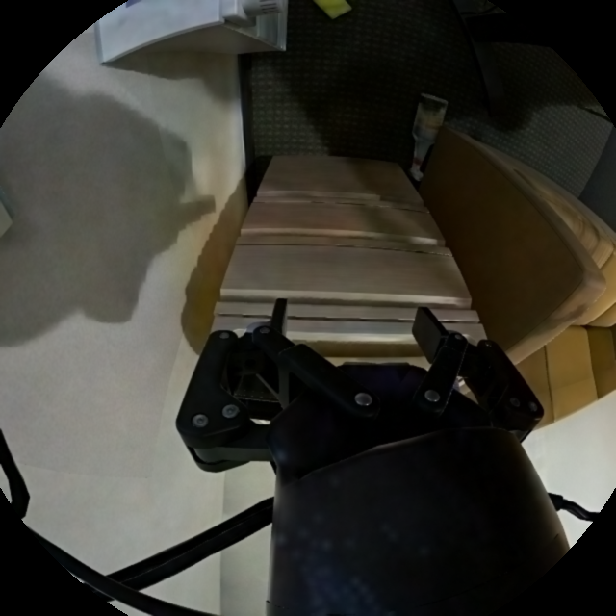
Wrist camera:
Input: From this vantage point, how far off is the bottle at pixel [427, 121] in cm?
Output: 51.5 cm
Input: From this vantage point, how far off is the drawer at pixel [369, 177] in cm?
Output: 55.2 cm
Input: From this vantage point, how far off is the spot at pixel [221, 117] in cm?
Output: 41.1 cm
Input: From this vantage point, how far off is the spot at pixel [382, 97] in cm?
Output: 53.1 cm
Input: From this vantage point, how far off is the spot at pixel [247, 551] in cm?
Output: 46.9 cm
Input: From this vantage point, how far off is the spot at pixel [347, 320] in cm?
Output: 31.3 cm
